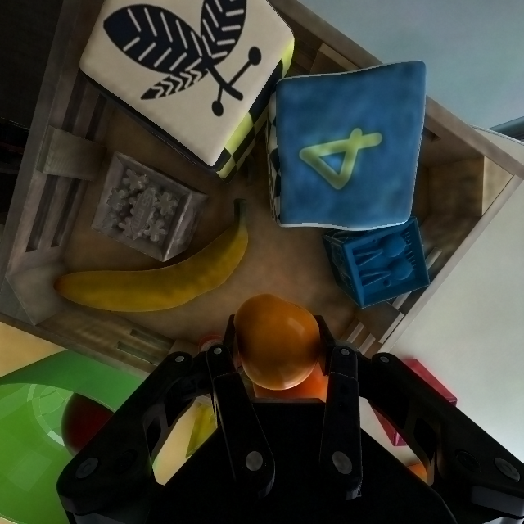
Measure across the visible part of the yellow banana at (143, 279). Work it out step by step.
Actual size ≈ 14.9 cm
Endpoints: (86, 305), (247, 234)
Size in the image = √((247 − 86)² + (305 − 234)²) = 176 px
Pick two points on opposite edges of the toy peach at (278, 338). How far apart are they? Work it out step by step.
Actual size ≈ 5.6 cm
Endpoints: (270, 294), (287, 388)
Size in the image = √((287 − 270)² + (388 − 294)²) = 96 px
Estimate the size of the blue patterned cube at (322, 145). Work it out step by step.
Actual size ≈ 8.2 cm
Endpoints: (266, 145), (420, 145)
Size in the image = 420 − 266 = 154 px
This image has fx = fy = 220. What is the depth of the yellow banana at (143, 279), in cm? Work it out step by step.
Depth = focal length × actual size ÷ size in the image = 220 × 14.9 ÷ 176 = 18.6 cm
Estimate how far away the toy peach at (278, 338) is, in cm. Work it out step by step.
Depth = focal length × actual size ÷ size in the image = 220 × 5.6 ÷ 96 = 12.8 cm
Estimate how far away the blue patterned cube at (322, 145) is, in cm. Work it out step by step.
Depth = focal length × actual size ÷ size in the image = 220 × 8.2 ÷ 154 = 11.7 cm
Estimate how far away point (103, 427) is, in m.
0.076
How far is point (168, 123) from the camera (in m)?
0.109
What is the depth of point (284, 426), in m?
0.079
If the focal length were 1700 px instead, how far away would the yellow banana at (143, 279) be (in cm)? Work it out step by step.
Depth = focal length × actual size ÷ size in the image = 1700 × 14.9 ÷ 176 = 143.9 cm
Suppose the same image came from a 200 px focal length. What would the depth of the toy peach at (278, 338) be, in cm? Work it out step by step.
Depth = focal length × actual size ÷ size in the image = 200 × 5.6 ÷ 96 = 11.7 cm
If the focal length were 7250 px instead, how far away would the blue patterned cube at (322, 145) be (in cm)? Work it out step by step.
Depth = focal length × actual size ÷ size in the image = 7250 × 8.2 ÷ 154 = 386.0 cm
